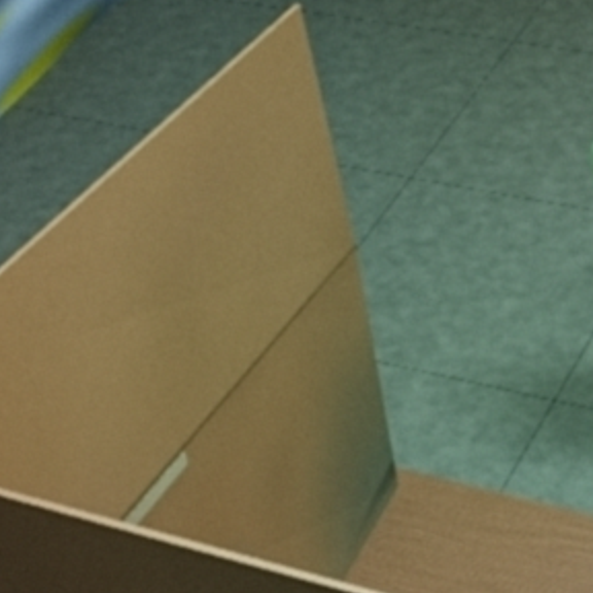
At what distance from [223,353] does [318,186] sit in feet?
0.823

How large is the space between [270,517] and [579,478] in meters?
1.425

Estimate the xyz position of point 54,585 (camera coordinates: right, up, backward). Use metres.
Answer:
(-0.187, -0.224, -1.454)

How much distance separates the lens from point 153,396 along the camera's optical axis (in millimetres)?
1860

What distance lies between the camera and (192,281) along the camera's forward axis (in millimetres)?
1899

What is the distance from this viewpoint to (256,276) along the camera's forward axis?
2012 millimetres

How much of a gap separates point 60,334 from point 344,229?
55.1 centimetres

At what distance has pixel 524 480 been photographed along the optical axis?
3.458m

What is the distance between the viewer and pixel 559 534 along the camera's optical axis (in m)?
2.337

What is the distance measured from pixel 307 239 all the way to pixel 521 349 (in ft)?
5.625

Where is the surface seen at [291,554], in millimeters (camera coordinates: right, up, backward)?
(-7, -304, -2192)

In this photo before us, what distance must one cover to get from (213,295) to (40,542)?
0.557 meters

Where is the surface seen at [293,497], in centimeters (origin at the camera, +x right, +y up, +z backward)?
(-0.4, -23.3, -217.2)

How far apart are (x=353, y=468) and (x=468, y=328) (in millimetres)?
1551

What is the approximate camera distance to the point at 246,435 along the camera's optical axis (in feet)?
6.693

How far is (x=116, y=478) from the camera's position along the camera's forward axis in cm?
181.8

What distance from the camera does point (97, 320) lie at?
176.1cm

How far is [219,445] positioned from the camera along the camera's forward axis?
6.526ft
